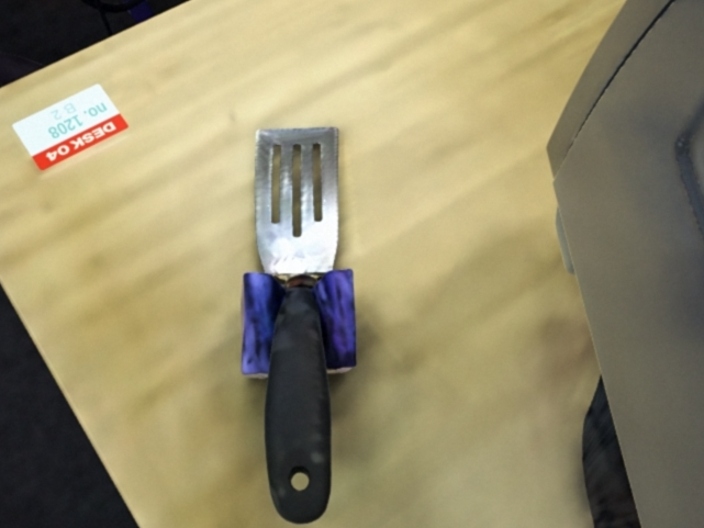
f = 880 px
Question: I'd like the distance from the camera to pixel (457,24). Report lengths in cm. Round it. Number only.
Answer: 52

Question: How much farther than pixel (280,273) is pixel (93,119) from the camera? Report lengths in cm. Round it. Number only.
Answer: 6

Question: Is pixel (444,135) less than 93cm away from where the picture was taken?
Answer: yes

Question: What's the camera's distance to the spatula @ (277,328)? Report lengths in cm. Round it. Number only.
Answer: 37

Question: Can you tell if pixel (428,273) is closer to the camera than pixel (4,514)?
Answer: yes

